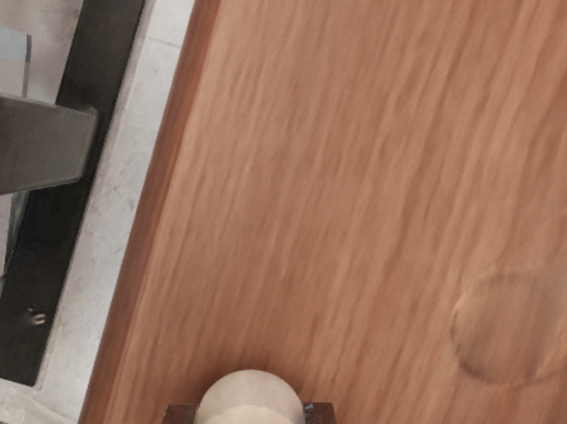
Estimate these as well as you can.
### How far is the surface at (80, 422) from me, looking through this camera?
About 21.1cm.

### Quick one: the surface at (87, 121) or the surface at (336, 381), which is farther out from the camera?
The surface at (87, 121) sits farther back.

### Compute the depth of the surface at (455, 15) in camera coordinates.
Looks like 20.0cm.

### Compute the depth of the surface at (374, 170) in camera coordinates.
It's 20.3cm away.

